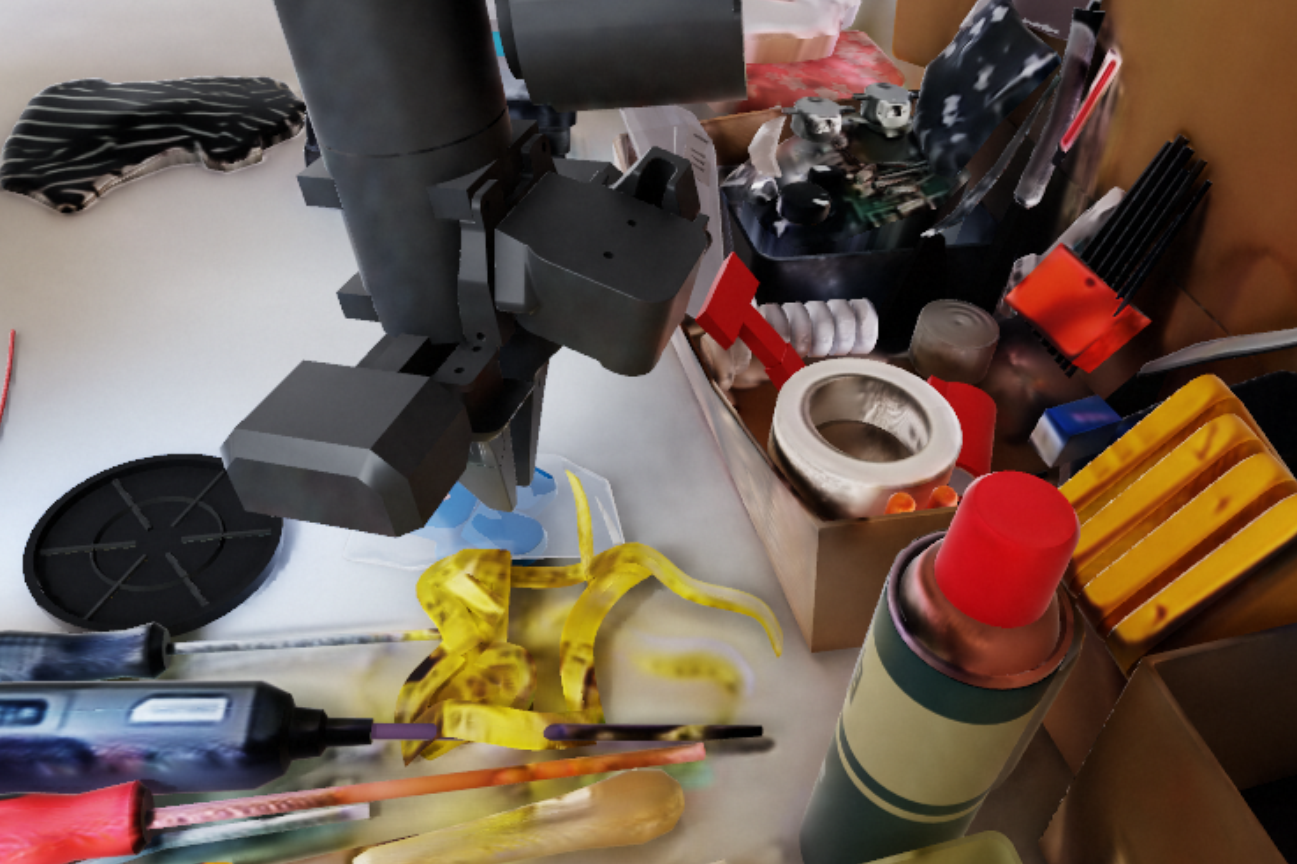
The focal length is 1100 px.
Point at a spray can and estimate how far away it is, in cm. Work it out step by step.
Position in the image: (924, 762)
Endpoints: (848, 692), (1008, 756)
Apparent size = √((1008 - 848)² + (756 - 692)²) = 172 px
Physical size ≈ 4.7 cm
Depth = focal length × physical size / apparent size = 1100 × 4.7 / 172 = 30.1 cm
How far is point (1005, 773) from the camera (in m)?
0.392
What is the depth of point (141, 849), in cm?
33.5
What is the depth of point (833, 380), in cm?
45.5
